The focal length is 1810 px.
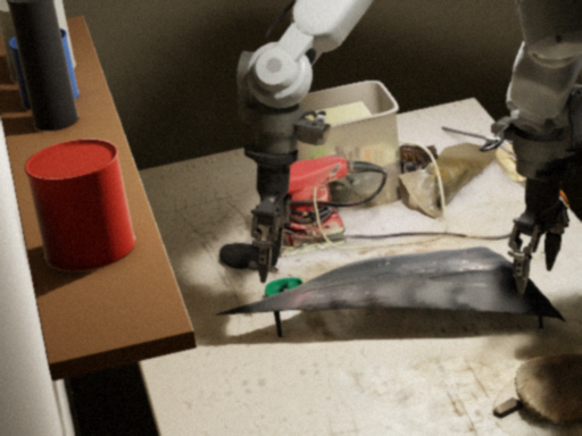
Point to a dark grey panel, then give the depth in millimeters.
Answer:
(482,271), 2690 millimeters

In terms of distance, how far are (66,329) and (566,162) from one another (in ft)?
2.753

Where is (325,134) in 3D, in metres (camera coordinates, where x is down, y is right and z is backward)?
(-0.121, 0.050, -2.617)

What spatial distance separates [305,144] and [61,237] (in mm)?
986

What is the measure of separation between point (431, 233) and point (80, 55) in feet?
2.147

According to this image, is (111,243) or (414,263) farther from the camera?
(414,263)

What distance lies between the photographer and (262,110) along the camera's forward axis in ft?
8.617

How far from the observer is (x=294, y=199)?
2.965 m

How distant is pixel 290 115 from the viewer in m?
2.611

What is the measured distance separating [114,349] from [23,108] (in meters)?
0.749

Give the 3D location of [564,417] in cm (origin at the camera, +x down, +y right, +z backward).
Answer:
(26.8, 36.7, -243.4)

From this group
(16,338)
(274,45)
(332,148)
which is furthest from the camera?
(332,148)

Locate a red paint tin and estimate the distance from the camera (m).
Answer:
(90,232), 2.093 m

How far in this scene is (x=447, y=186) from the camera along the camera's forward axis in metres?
3.079

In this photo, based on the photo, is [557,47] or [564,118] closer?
[557,47]

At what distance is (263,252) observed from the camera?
8.745ft

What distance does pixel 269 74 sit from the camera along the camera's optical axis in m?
2.575

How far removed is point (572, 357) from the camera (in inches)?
99.50

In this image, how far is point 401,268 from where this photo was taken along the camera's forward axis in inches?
107.06
